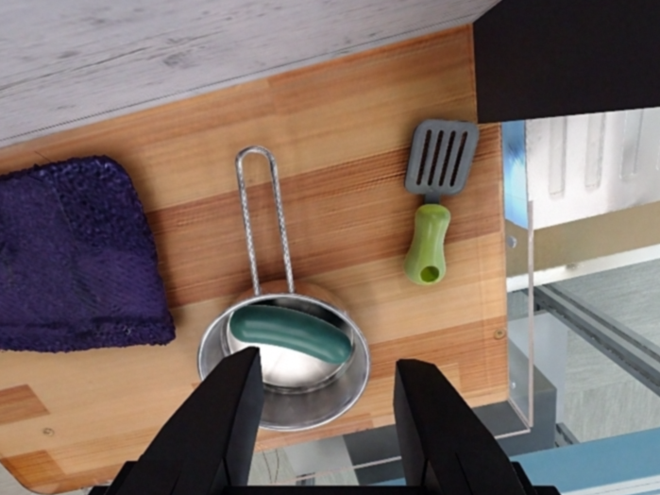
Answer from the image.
Find the depth of the purple folded towel at <69, 244>.
approximately 15.9 cm
Which one is more in the foreground, the green rounded cylinder at <288, 334> or the point at <635, 418>?
the green rounded cylinder at <288, 334>
Tell me the distance from the viewpoint to the point at <38, 264>.
approximately 16.2 cm
Along the viewing direction, how far away is the point at <131, 334>?
approximately 17.7 cm
the point at <542, 305> vs the point at <282, 358>, which is further away
the point at <542, 305>
Tell me how far into the scene the point at <644, 418> sits, measured from the camera.
approximately 95.8 cm
